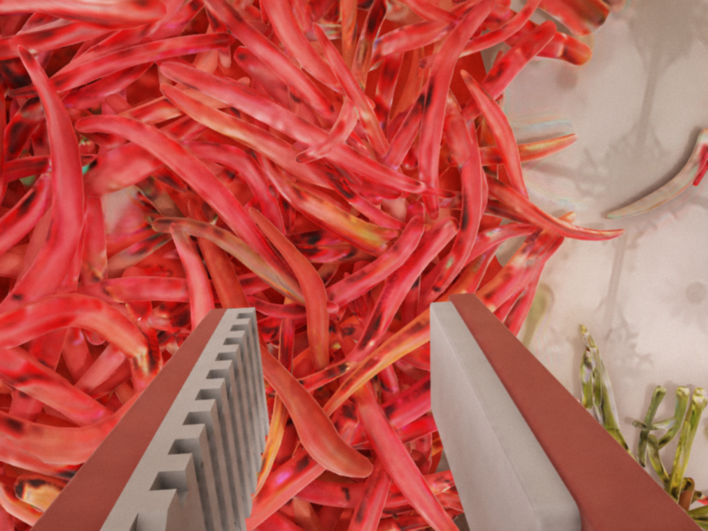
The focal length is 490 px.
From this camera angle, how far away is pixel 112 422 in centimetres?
16.3

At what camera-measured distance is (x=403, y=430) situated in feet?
0.619

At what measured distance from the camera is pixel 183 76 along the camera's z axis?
174mm

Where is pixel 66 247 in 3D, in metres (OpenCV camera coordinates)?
(-0.099, -0.006, 0.169)

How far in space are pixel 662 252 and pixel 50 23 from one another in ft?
0.891

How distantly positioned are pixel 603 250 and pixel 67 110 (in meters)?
0.230

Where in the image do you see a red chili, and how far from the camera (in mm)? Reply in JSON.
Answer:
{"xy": [308, 411], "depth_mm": 161}

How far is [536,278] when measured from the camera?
0.710ft

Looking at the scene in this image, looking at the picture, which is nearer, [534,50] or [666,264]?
[534,50]

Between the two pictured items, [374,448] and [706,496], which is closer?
[374,448]

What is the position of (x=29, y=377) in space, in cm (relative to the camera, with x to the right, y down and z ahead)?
(-10.3, 3.5, 15.6)

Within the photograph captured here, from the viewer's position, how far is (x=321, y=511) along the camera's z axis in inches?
7.76

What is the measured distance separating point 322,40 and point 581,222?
0.141 m

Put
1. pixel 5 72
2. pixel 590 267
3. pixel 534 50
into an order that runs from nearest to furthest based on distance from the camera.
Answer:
pixel 5 72 < pixel 534 50 < pixel 590 267

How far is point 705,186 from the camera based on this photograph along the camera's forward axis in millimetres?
235

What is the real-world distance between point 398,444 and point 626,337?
0.127 meters

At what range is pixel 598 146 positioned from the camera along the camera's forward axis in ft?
0.746

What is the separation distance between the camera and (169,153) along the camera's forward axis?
17.8 cm
